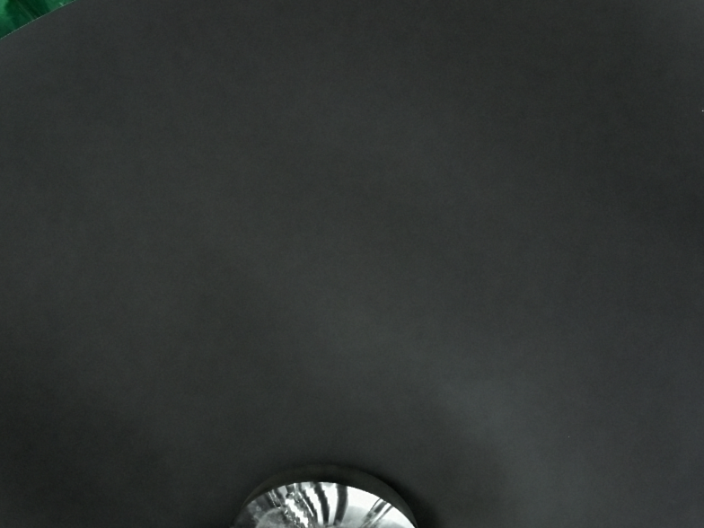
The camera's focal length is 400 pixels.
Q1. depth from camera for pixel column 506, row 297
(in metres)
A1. 0.142

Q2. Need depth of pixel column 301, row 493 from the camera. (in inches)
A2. 4.4

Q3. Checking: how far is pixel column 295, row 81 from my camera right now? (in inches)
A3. 6.3

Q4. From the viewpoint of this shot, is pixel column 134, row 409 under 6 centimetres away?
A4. nope

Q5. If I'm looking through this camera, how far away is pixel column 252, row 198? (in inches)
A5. 5.9

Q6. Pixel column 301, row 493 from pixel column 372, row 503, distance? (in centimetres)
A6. 2.3

